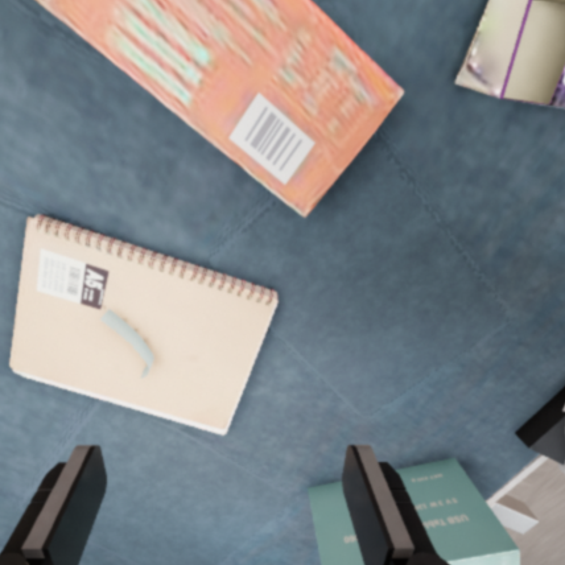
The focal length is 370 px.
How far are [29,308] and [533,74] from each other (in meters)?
0.416

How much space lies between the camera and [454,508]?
0.348m

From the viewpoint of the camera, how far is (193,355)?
1.055 ft

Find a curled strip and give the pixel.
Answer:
[127,329]

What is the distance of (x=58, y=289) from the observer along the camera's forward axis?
0.953ft

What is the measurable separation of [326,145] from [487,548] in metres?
0.344

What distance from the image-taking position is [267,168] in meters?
0.242

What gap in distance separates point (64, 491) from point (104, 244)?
223 mm

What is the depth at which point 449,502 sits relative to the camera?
0.355 m

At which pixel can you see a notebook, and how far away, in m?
(61,346), 0.307 m

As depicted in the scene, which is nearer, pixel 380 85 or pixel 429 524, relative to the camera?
pixel 380 85

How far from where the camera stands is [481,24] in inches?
10.71

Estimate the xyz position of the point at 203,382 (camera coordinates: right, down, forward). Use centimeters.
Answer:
(-7.5, 9.5, 33.1)

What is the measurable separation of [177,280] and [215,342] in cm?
6.5

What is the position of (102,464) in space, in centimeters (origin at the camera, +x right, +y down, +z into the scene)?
(-6.3, 6.4, 11.7)

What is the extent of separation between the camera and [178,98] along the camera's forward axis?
8.83 inches

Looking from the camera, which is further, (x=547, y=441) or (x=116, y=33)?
(x=547, y=441)

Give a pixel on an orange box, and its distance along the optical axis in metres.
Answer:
(186, 0), 0.210 metres

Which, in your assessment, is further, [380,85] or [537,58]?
[537,58]

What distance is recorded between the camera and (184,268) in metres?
0.295
